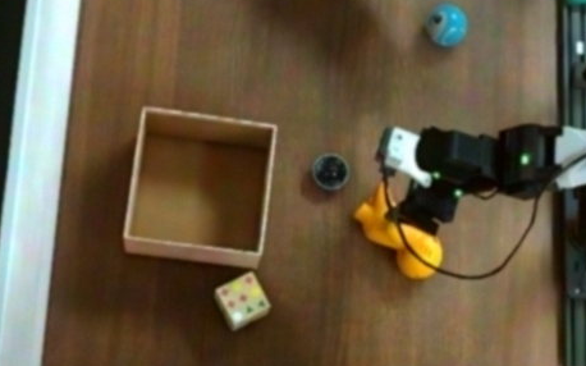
(1) How far do you reckon the open box at x=221, y=211 is from the patterned cube at x=245, y=306 in m? Answer in a sentence.
Solution: A string stretched from the open box at x=221, y=211 to the patterned cube at x=245, y=306 would measure 0.16m.
(2) How far do you reckon point x=168, y=275 is from point x=97, y=47 in m? Answer in a sentence.
Solution: A string stretched from point x=168, y=275 to point x=97, y=47 would measure 0.35m.
(3) How far do you reckon point x=5, y=31 is from point x=486, y=222 in m? Answer in a sentence.
Solution: A string stretched from point x=5, y=31 to point x=486, y=222 would measure 0.76m.
(4) How far do you reckon point x=343, y=206 is from point x=96, y=198 in m? Answer in a sentence.
Solution: A string stretched from point x=343, y=206 to point x=96, y=198 would measure 0.35m.
(5) Is the open box at x=221, y=211 nearer the camera than point x=5, y=31, or is it the reverse? Answer in a sentence.
Solution: Of the open box at x=221, y=211 and point x=5, y=31, nearest the camera position is point x=5, y=31.
(6) distance from camera to the patterned cube at x=245, y=306 in m? Answer in a sentence.
Solution: The distance from the camera to the patterned cube at x=245, y=306 is 1.66m.
